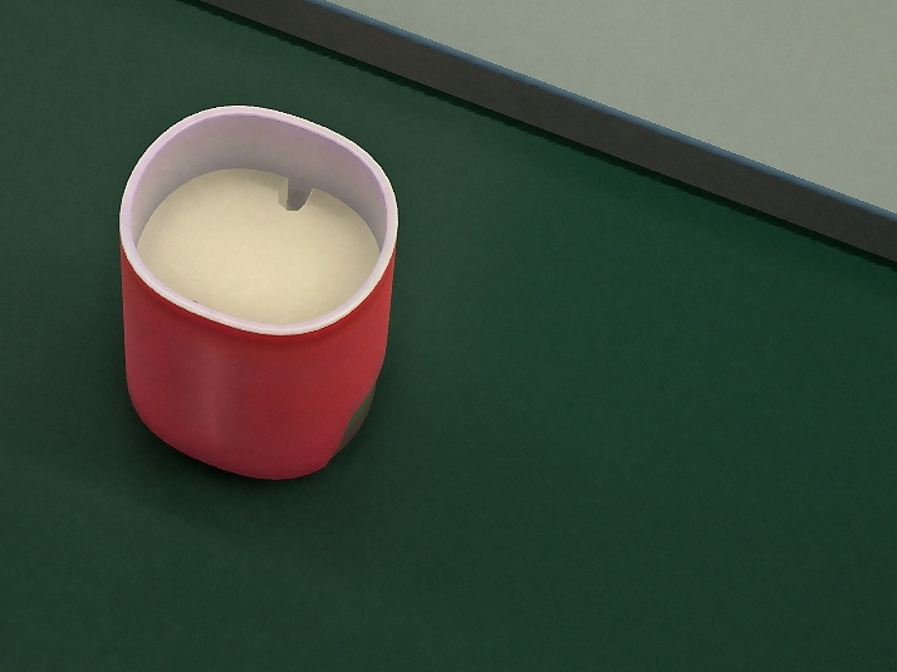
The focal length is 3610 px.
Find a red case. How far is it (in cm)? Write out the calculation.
Location: (288, 309)
Opposite edges: (121, 279), (390, 305)
Size in the image = √((390 − 121)² + (305 − 279)²) = 270 px
Actual size ≈ 3.0 cm
Distance from the camera = focal length × actual size ÷ size in the image = 3610 × 3.0 ÷ 270 = 40.1 cm
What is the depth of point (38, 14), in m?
0.449
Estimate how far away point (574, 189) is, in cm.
43.9
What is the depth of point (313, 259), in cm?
40.4
